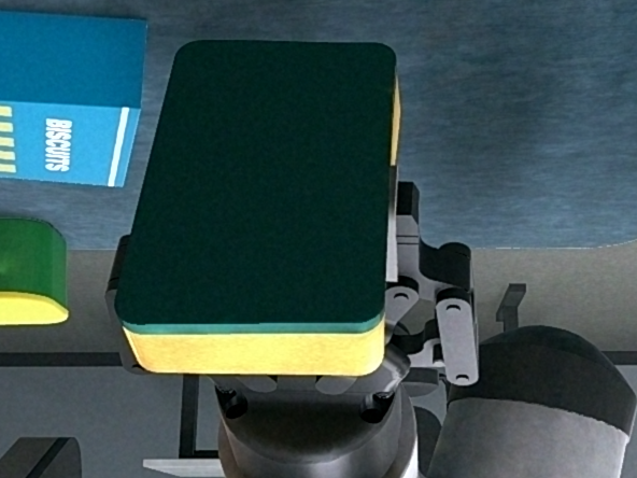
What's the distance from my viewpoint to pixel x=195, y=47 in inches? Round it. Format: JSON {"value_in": 14}
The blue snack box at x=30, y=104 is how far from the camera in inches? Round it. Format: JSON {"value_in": 23}
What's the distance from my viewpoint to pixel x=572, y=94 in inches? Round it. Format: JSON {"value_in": 27}
